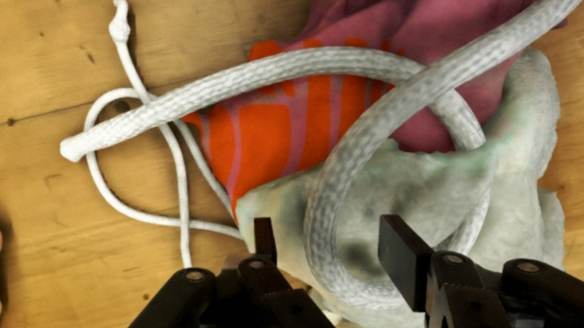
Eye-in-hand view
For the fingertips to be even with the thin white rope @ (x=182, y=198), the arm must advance 7.2 centimetres.
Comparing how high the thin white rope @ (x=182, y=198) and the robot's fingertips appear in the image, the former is higher.
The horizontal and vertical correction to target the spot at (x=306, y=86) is 0.4 centimetres to the left and 5.8 centimetres up.
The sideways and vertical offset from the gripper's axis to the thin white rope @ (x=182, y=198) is 7.2 centimetres to the left and 1.2 centimetres down.
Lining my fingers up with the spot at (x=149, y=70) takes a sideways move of 9.1 centimetres to the left.
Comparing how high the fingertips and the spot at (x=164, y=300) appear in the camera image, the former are higher.
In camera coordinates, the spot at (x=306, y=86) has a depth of 19.7 centimetres.
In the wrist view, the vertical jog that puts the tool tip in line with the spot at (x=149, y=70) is 6.4 centimetres up.
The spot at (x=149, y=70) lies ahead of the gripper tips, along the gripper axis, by 8.5 centimetres.
